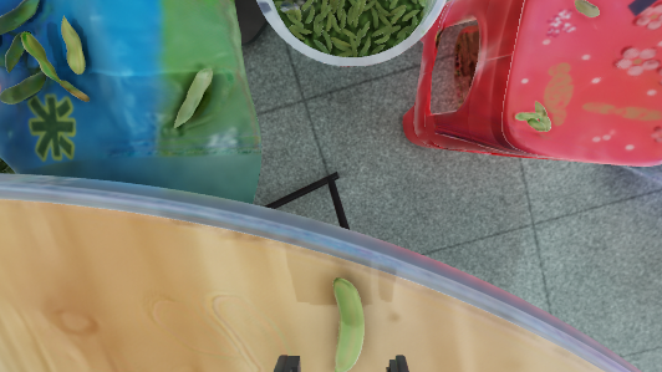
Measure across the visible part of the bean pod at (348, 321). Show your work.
Real size ~ 3.9 cm
Endpoints: (348, 281), (349, 369)
Apparent size = sqrt((349 - 348)**2 + (369 - 281)**2) = 88 px
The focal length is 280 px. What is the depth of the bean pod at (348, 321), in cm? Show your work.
Depth = focal length * real size / apparent size = 280 * 3.9 / 88 = 12.4 cm
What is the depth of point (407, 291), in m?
0.125
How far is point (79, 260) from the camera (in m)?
0.122
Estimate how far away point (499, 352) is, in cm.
13.1
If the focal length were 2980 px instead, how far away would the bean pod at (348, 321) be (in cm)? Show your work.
Depth = focal length * real size / apparent size = 2980 * 3.9 / 88 = 132.1 cm
